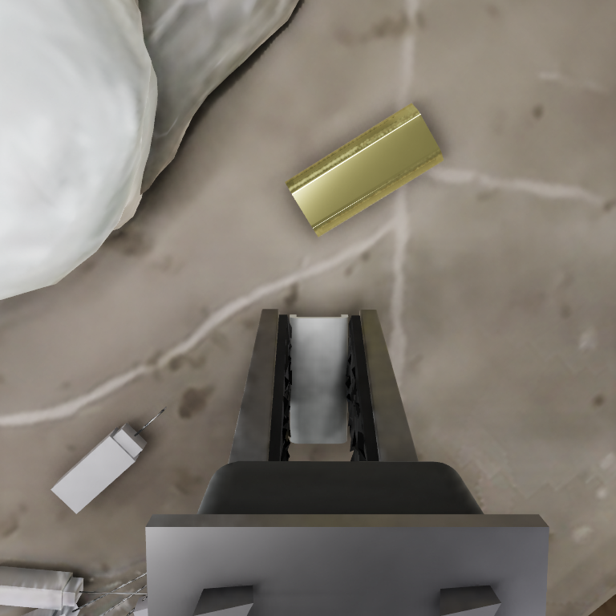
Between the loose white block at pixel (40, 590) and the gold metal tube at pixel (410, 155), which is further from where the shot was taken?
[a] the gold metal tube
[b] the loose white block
b
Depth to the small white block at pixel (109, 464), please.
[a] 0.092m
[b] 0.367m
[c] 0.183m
c
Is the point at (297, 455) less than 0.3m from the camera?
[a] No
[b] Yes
b
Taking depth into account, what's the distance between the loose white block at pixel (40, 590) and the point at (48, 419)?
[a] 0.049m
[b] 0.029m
a
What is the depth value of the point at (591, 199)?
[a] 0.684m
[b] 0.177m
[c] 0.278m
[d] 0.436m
b
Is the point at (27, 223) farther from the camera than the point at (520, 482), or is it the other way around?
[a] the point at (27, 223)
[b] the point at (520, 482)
b
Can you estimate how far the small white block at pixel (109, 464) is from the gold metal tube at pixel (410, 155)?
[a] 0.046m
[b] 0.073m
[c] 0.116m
c
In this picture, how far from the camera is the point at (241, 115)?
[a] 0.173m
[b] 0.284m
a
